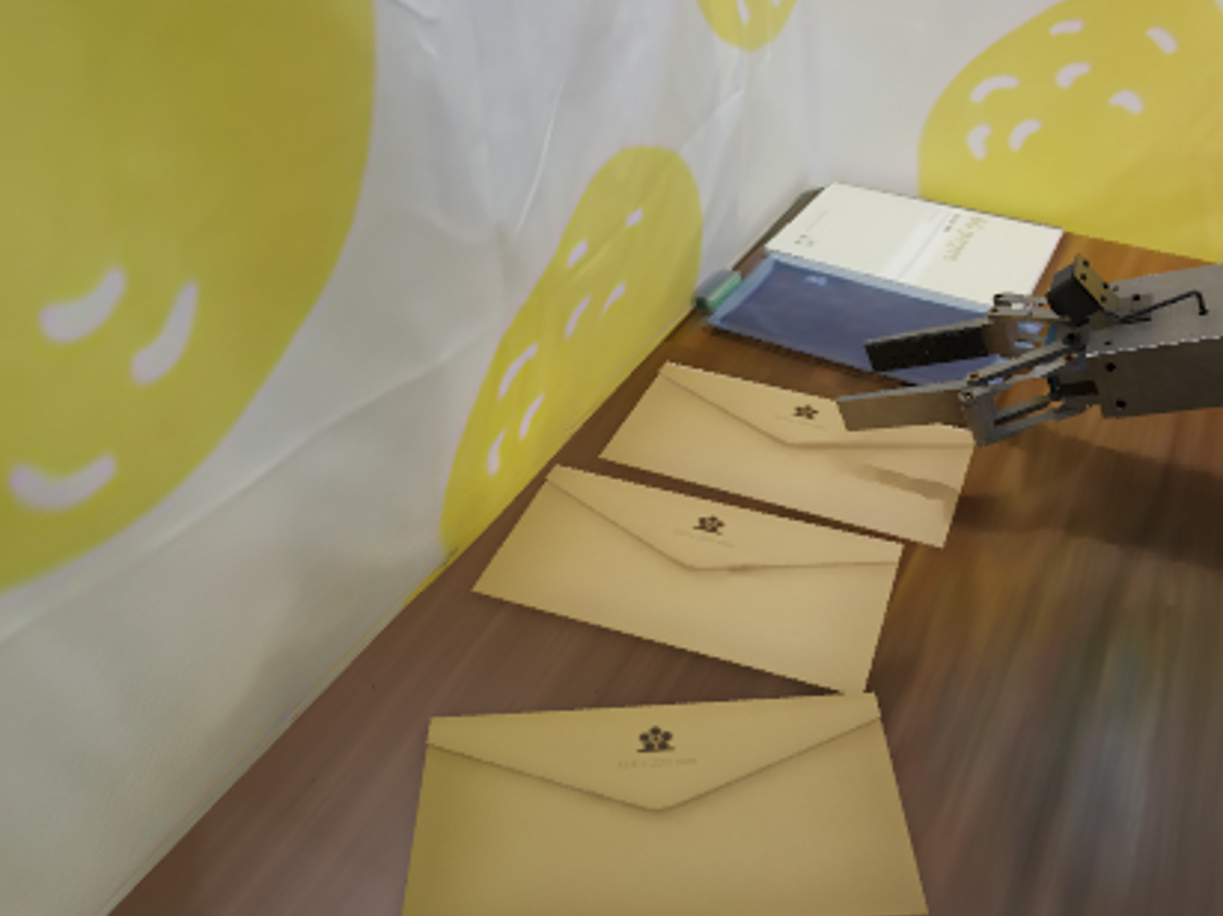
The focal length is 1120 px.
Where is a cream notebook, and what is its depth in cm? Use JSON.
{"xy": [941, 263], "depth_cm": 86.0}
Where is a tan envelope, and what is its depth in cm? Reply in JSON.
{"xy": [709, 852], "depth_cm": 46.9}
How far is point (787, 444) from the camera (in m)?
0.691
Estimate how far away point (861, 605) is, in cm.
58.1
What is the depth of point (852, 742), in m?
0.512
